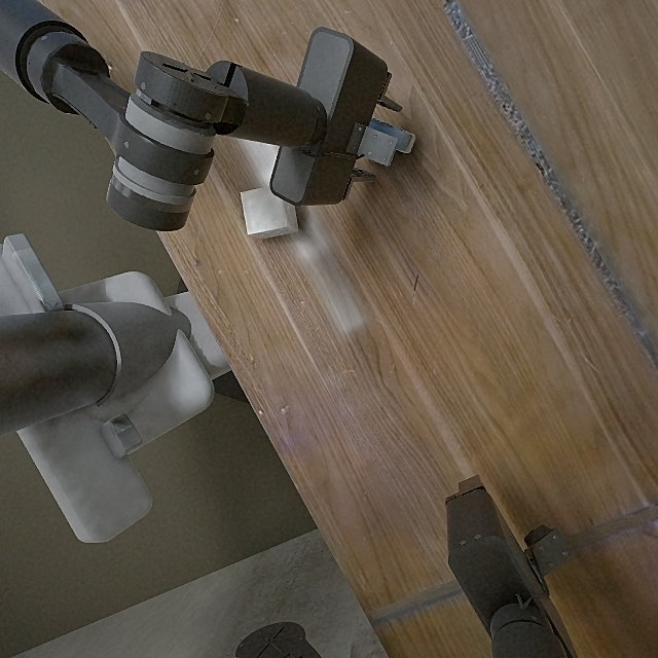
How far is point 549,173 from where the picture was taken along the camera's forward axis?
525 millimetres

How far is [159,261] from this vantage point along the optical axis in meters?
1.582

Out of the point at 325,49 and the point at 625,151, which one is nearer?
the point at 325,49

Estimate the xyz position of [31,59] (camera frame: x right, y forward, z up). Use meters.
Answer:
(-0.207, 0.312, 0.188)

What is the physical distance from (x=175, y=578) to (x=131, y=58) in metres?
1.734

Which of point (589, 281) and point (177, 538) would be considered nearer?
point (589, 281)

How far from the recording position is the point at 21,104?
162.6 centimetres

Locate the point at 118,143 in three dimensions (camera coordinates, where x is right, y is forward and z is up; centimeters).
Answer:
(-13.4, 28.7, 11.9)

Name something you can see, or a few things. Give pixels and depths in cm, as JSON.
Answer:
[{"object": "white cube", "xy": [260, 212], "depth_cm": 54.3}]

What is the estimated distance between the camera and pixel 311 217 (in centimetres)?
58.5

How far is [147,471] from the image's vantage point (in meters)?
1.676

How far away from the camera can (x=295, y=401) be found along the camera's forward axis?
614mm

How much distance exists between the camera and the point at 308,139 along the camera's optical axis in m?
0.385

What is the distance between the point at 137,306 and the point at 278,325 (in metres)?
0.369

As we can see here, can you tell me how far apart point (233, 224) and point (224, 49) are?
0.735 feet

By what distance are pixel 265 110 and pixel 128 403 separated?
612mm

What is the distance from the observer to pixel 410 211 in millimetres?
560

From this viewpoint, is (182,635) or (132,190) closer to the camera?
(132,190)
